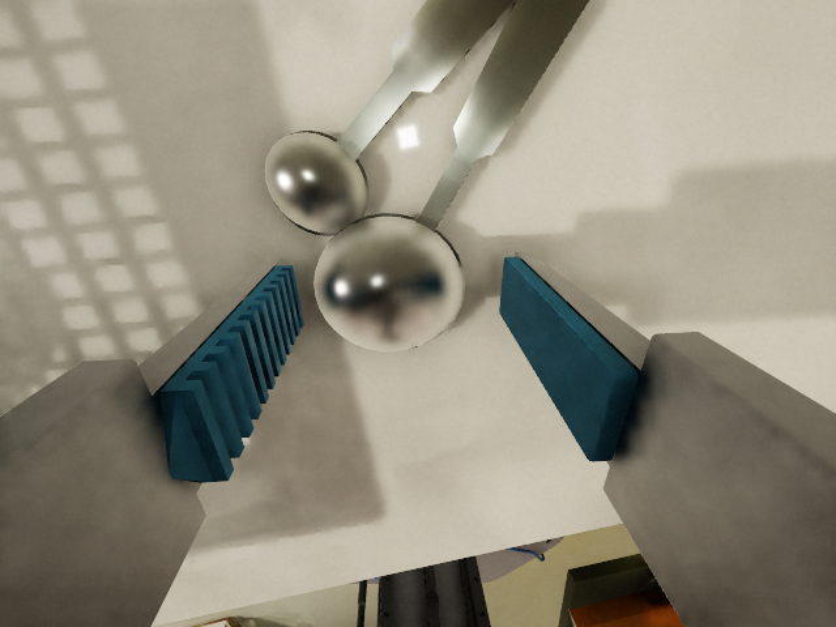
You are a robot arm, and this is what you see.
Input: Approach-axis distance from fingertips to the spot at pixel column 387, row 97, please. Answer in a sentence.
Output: Counting only the direction the gripper points, the spot at pixel column 387, row 97 is ahead of the jaw tips by 1.3 cm.
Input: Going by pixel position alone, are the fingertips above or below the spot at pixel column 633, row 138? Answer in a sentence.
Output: In the photo, the fingertips are below the spot at pixel column 633, row 138.
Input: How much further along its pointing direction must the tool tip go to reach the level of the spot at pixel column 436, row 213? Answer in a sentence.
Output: The approach depth from the fingertips to the spot at pixel column 436, row 213 is about 0.9 cm.
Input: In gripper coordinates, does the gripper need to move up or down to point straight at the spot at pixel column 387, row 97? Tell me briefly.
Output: The gripper should go up.
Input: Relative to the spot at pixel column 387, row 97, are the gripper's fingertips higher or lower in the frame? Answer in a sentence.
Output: The gripper's fingertips are lower in the frame.
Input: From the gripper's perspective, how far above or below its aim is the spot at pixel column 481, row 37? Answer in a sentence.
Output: Measured in the wrist cam image, the spot at pixel column 481, row 37's vertical distance from the end effector's aim line is 5.5 cm up.
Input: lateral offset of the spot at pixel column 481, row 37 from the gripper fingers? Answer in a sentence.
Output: Laterally, the spot at pixel column 481, row 37 lies away from the gripper tips by 2.0 cm to the right.
